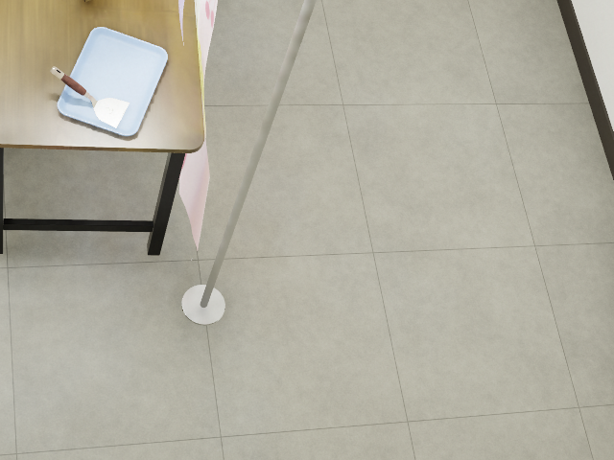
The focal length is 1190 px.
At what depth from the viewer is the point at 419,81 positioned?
4.419 m

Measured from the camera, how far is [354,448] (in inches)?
144.45

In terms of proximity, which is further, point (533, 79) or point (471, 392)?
point (533, 79)

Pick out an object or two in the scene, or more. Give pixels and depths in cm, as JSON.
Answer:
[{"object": "blue tray", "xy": [143, 63], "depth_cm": 327.2}, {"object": "silver spatula", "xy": [105, 112], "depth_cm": 316.6}]

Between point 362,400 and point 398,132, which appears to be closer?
point 362,400

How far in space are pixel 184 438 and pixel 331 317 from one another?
25.11 inches

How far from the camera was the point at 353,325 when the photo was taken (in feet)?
12.705

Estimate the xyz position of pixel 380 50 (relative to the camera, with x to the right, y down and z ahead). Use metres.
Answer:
(0.275, -0.673, 4.449)

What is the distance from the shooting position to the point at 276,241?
395.9cm

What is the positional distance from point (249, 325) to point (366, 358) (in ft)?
1.278

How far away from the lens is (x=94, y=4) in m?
3.334

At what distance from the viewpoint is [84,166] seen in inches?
154.80

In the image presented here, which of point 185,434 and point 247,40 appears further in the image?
point 247,40

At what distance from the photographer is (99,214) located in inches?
151.93

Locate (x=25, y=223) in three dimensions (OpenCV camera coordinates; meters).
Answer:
(-0.849, -0.019, 3.585)

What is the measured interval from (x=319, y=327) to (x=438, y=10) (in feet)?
4.839

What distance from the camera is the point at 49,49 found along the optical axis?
3.229 meters

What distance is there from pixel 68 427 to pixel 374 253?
1.179 meters
